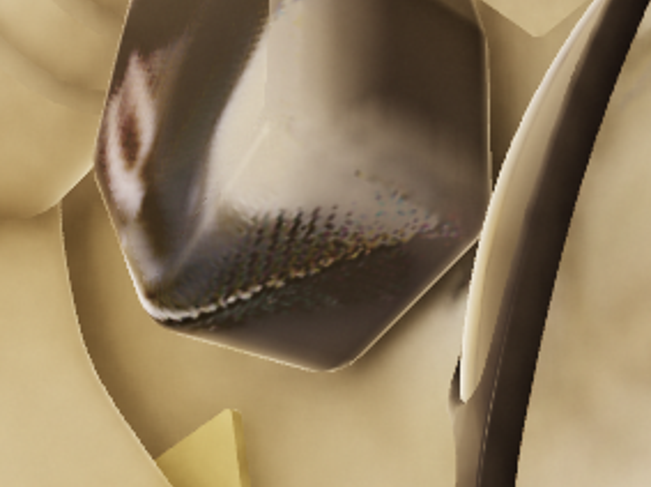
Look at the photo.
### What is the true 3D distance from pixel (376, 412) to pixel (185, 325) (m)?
0.035 m

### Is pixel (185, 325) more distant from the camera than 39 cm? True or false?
false

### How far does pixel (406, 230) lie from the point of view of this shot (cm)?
16.3 cm

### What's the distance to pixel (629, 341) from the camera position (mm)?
148 mm

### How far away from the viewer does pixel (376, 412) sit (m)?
0.181 m

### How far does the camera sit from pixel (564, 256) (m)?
0.160 m

